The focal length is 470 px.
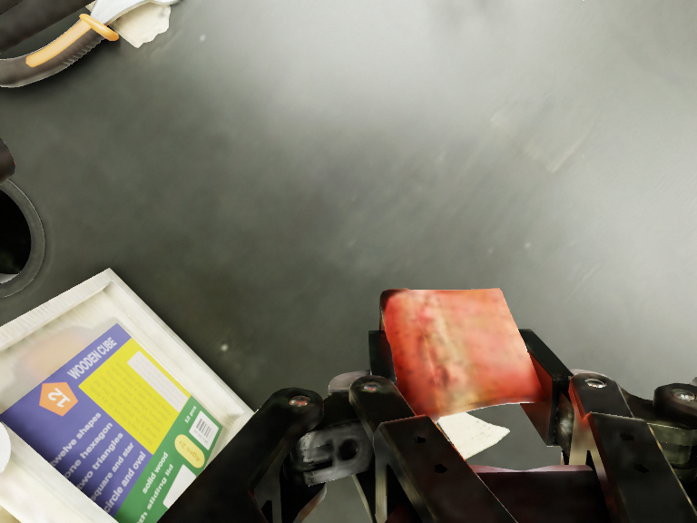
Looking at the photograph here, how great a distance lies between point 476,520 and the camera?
0.073 metres

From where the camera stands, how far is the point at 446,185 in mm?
287

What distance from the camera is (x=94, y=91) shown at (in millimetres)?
274

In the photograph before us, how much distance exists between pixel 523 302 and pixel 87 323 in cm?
26.5

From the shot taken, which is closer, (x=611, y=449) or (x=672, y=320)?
(x=611, y=449)

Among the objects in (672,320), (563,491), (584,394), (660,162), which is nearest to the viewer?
(563,491)

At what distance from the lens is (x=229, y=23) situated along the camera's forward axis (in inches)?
10.38

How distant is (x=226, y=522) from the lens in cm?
7.9

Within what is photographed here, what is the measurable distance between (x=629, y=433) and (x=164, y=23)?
287 mm

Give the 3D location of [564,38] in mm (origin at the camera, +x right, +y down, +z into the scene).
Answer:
(121, -125, 264)

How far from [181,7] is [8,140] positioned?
132mm

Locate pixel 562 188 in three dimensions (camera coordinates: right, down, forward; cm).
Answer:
(13.0, -4.4, 28.6)

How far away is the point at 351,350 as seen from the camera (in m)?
0.316

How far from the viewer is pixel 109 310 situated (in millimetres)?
291

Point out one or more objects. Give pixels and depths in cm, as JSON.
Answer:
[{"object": "pliers", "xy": [9, 73], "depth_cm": 25.4}, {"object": "red block", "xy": [478, 339], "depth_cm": 15.1}]

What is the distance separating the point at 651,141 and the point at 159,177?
295 mm

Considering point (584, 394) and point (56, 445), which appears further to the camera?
point (56, 445)

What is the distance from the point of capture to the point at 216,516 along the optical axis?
0.264 ft
